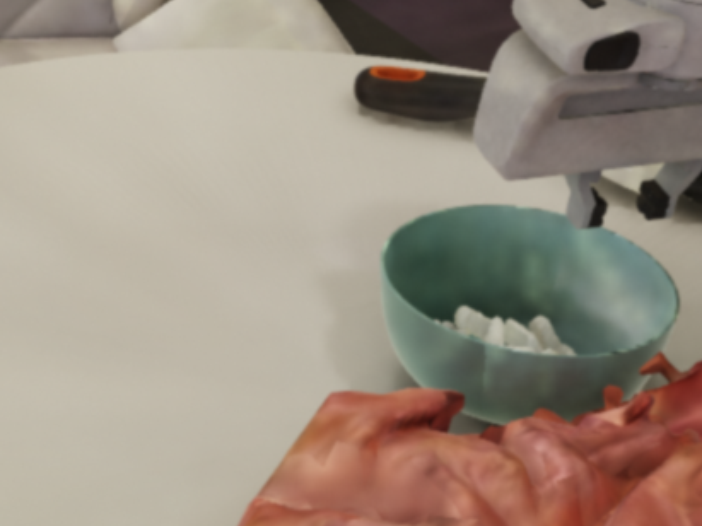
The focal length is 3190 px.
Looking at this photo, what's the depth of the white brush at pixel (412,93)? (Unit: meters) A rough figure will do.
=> The white brush at pixel (412,93) sits about 2.1 m away.
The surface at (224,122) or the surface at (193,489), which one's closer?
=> The surface at (193,489) is in front.
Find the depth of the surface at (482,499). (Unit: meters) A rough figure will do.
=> Maybe 1.6 m.
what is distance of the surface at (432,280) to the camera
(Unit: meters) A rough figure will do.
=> Somewhere near 1.9 m.
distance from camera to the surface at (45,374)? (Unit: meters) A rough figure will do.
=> Close to 1.8 m.
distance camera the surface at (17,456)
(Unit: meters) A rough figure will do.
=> The depth is 1.7 m.
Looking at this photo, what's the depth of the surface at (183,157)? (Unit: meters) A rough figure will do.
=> Around 2.0 m.
